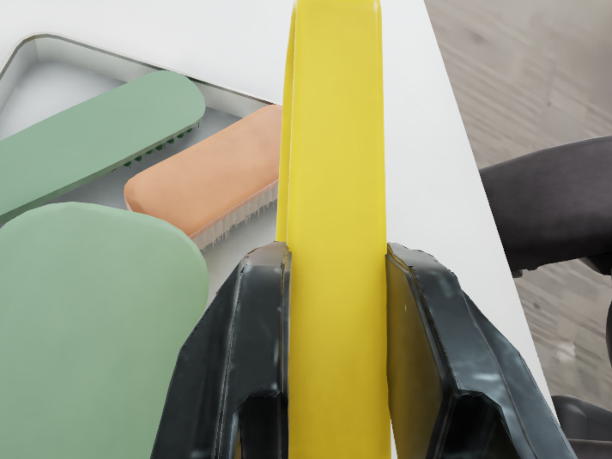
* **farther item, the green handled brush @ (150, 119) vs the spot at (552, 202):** spot at (552, 202)
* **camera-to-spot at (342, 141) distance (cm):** 10.4
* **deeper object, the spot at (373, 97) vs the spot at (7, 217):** spot at (7, 217)
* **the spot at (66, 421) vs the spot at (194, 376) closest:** spot at (194, 376)
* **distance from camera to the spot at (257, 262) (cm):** 8.2
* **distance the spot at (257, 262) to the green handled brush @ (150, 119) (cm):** 16.1
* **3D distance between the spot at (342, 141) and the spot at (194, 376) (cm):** 5.8
